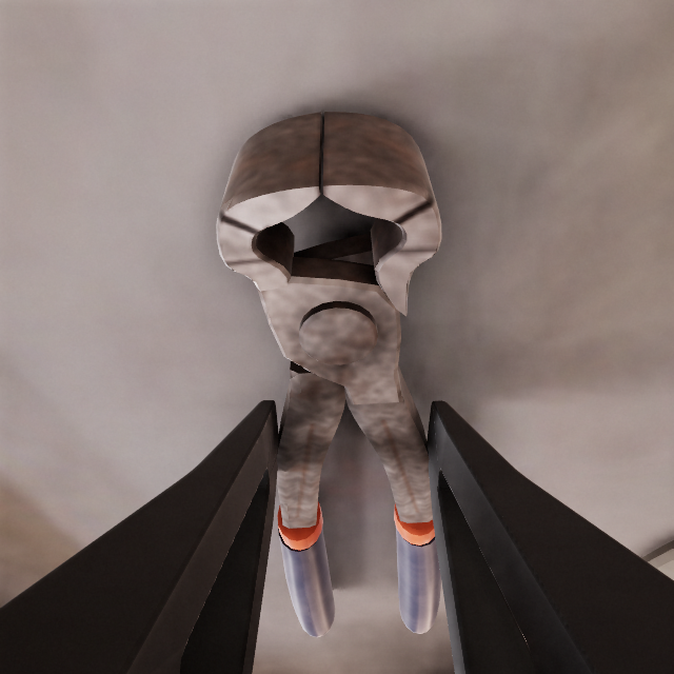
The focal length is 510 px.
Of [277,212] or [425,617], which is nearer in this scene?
[277,212]

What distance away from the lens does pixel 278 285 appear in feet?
0.250

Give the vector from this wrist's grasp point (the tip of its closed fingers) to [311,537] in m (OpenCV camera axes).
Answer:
(-0.010, 0.033, 0.019)

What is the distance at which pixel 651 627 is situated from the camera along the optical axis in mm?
48

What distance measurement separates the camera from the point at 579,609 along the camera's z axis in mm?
50

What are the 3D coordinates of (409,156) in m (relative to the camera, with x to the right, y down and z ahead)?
(0.010, -0.024, 0.068)

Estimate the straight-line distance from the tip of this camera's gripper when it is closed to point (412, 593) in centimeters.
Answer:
7.6

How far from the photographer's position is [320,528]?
0.450 ft

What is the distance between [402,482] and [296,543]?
0.035 meters

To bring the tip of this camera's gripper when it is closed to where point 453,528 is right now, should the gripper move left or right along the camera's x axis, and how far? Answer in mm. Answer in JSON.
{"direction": "right", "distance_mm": 19}

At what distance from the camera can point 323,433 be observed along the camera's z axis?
104mm

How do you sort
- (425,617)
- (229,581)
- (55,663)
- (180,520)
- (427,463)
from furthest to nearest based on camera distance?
(425,617) → (427,463) → (229,581) → (180,520) → (55,663)

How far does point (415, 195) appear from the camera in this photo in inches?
2.45

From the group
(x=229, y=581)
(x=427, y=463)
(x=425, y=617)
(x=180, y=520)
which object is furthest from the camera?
(x=425, y=617)

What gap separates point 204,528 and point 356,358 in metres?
0.035

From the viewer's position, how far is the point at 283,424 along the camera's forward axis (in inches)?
4.11

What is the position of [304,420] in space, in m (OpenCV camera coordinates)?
(-0.006, 0.016, 0.101)

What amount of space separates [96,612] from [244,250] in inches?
1.78

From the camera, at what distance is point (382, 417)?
101 mm

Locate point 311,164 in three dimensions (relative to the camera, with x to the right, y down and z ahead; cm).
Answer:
(-0.3, -2.1, 6.3)

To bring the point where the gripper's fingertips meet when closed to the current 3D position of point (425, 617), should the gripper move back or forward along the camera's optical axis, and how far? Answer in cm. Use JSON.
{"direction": "forward", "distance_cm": 5.5}

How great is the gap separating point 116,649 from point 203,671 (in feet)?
0.159

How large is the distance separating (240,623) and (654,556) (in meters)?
0.150

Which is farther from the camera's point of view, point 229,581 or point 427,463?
point 427,463

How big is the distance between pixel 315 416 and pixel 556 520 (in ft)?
0.157

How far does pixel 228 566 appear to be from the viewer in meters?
0.095

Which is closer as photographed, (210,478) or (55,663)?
(55,663)
